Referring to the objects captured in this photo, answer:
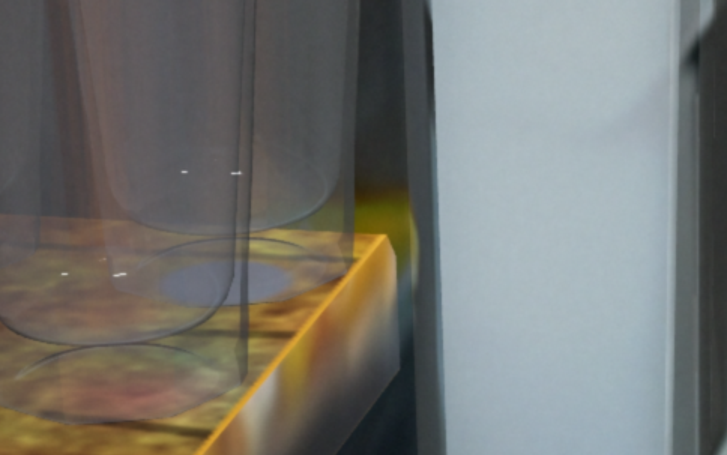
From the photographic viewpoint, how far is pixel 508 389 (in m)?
0.705

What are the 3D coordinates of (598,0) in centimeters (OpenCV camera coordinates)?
(4.1, -4.0, 67.5)

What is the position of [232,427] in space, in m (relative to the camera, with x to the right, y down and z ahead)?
(-0.020, 0.030, 0.585)

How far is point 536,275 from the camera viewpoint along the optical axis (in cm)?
69.6

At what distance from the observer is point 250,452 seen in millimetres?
594

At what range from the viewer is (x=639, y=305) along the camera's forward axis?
0.692 m

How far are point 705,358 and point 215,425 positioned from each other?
152 mm

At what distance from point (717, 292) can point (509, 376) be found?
4.8 centimetres

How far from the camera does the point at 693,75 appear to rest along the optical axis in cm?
68.3

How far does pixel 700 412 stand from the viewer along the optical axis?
0.709 metres

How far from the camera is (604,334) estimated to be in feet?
2.282

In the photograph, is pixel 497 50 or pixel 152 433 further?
pixel 497 50

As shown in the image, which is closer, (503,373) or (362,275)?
(362,275)

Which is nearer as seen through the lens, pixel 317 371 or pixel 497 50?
pixel 317 371

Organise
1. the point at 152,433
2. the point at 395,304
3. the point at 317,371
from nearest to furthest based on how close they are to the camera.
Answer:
1. the point at 152,433
2. the point at 317,371
3. the point at 395,304

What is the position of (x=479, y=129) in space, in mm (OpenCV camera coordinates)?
(21, -17, 689)

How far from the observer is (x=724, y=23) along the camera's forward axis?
27.89 inches

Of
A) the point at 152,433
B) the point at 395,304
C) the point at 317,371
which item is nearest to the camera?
the point at 152,433

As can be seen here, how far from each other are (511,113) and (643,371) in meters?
0.053

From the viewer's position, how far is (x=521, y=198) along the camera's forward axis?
2.269ft

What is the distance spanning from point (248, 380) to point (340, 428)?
4.5 cm

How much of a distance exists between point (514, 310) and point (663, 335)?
28 mm
